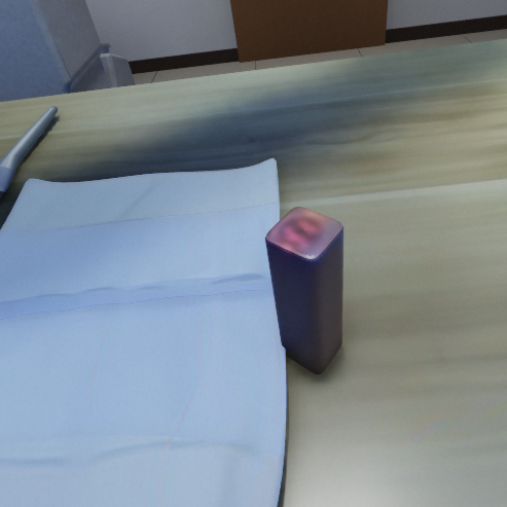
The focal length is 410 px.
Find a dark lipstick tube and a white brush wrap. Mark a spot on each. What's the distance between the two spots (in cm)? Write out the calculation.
Dark lipstick tube: at (312, 355), depth ~ 16.8 cm
White brush wrap: at (120, 432), depth ~ 16.3 cm
Gap in the image plane ~ 8.2 cm
Depth gap = 16.8 - 16.3 = 0.5 cm
Straight-line distance = sqrt(gap in the image plane**2 + depth gap**2) = sqrt(8.2**2 + 0.5**2) = 8.2 cm
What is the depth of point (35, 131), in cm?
37.9
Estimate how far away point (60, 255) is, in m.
0.26
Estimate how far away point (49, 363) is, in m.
0.20
